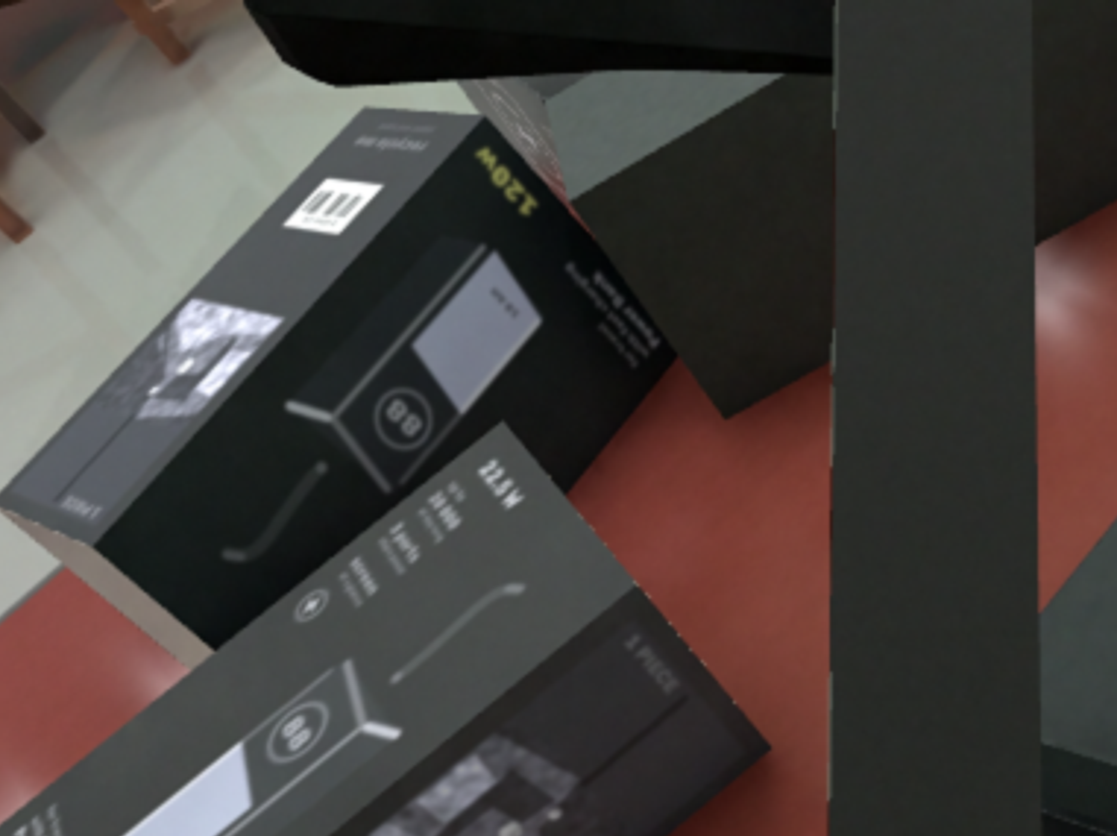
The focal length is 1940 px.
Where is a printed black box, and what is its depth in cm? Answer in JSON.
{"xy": [347, 790], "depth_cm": 46.6}
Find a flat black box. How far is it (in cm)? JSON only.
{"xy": [971, 661], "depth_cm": 11.2}
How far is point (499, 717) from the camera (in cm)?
46.5
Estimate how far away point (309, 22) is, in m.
0.219
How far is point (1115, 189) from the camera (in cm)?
59.1
